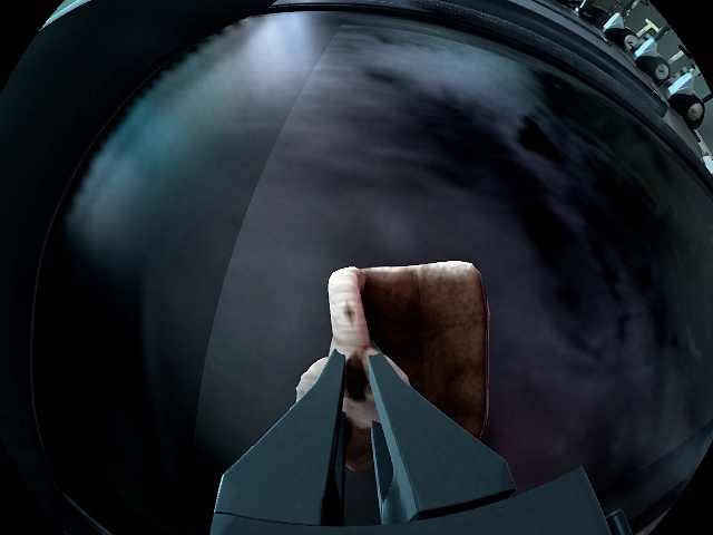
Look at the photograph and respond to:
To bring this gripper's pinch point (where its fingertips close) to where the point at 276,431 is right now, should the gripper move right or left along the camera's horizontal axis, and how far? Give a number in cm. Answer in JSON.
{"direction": "left", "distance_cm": 1.7}

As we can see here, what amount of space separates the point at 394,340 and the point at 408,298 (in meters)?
0.020

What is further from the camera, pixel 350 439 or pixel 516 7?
pixel 516 7

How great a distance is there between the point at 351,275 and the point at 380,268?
0.022m

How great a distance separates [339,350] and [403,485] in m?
0.058

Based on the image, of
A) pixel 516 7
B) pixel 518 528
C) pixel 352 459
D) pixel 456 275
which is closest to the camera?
pixel 518 528

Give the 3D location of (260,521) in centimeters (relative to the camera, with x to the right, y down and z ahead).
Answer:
(-1.5, 3.9, 2.7)

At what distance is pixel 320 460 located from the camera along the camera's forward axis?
42mm

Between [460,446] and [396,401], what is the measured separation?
0.071ft

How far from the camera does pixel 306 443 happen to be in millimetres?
47

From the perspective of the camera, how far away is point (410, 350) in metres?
0.113

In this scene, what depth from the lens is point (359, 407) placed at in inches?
3.49

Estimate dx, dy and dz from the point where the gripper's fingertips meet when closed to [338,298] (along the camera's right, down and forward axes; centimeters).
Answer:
(-0.6, -2.4, -1.4)

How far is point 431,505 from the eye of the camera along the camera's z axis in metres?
0.030

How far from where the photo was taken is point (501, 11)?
1.770 ft

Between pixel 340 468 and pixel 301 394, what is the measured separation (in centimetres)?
3.2

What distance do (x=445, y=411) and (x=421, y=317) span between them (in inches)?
1.68

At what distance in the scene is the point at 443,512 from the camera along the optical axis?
1.26 inches

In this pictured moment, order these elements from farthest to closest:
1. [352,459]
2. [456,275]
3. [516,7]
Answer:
[516,7]
[456,275]
[352,459]

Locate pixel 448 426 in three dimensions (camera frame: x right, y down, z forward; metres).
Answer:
(0.020, 0.034, 0.050)

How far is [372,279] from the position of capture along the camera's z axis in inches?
4.67

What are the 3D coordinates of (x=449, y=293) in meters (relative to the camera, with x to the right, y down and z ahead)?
(0.040, 0.011, 0.112)

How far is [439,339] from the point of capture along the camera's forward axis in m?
0.111

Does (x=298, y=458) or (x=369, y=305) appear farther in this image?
(x=369, y=305)

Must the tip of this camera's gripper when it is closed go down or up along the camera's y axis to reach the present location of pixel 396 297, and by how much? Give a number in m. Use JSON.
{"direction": "up", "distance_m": 0.022}

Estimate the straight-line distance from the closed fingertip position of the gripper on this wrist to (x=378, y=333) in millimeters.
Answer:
15

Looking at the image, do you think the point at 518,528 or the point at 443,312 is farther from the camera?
the point at 443,312
